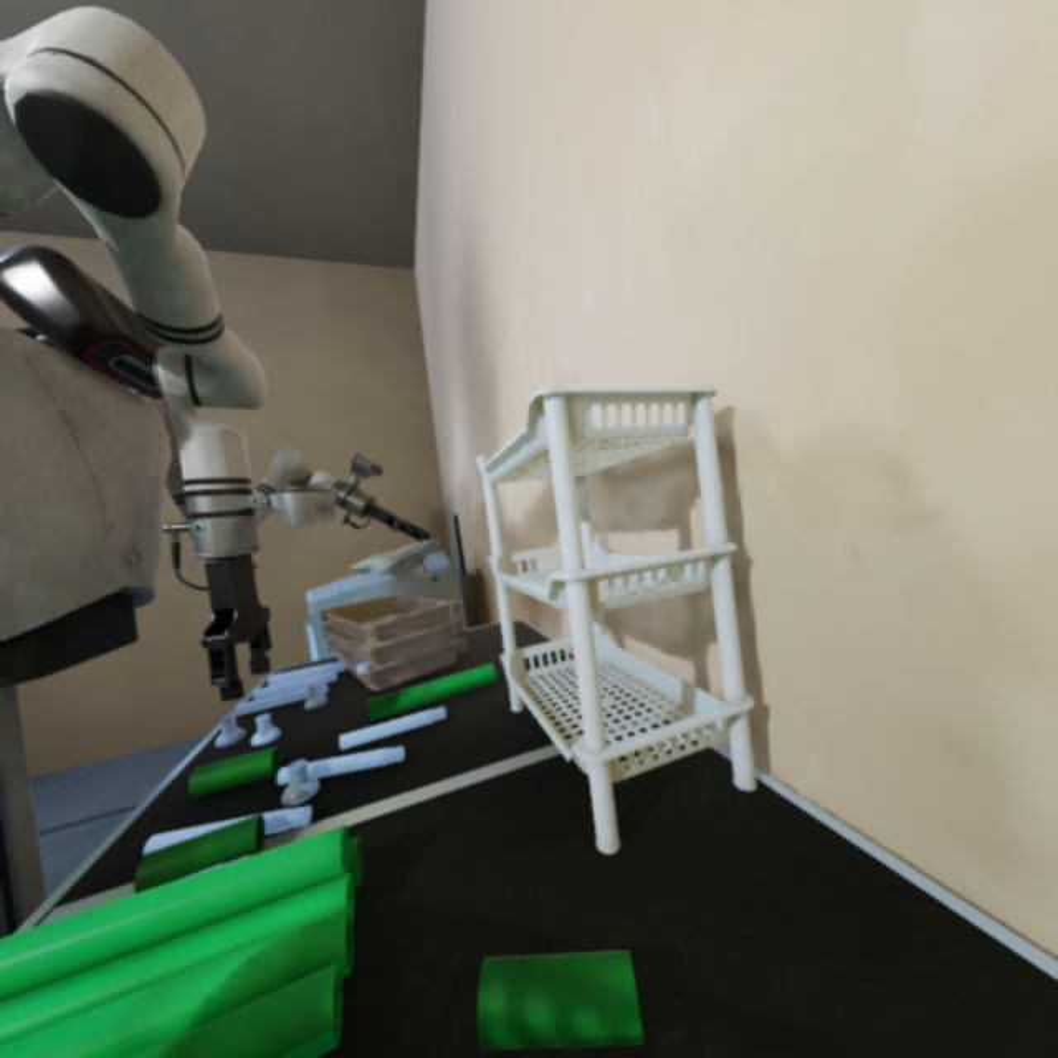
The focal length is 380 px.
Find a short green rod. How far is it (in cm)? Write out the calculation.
Pixel: (571, 1010)
Opposite edges: (477, 1003), (638, 997)
Size in pixels = sqrt((638 - 477)**2 + (1003 - 997)**2) = 161 px
Actual size ~ 7.9 cm
Distance from the camera = focal length * actual size / size in pixels = 380 * 7.9 / 161 = 18.6 cm
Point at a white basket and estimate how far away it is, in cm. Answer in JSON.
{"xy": [509, 468], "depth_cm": 42.0}
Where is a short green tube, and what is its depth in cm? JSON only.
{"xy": [252, 764], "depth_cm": 43.5}
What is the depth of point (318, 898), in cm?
25.2
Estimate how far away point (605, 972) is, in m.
0.191
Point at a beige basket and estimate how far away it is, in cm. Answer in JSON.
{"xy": [386, 655], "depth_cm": 66.8}
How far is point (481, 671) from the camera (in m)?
0.624
